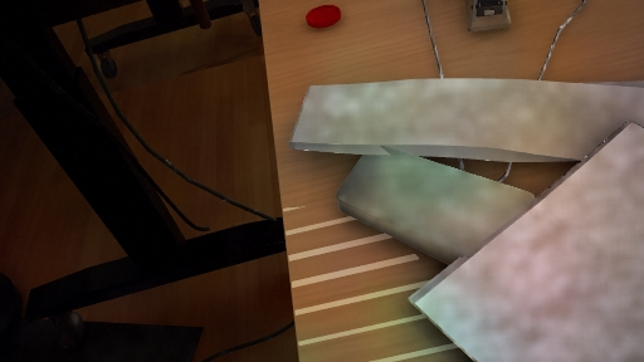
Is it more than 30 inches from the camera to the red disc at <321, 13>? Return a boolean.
False
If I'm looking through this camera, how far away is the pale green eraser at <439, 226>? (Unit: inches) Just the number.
11.9
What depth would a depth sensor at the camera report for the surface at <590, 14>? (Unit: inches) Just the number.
17.1
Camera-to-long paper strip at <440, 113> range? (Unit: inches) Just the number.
13.7
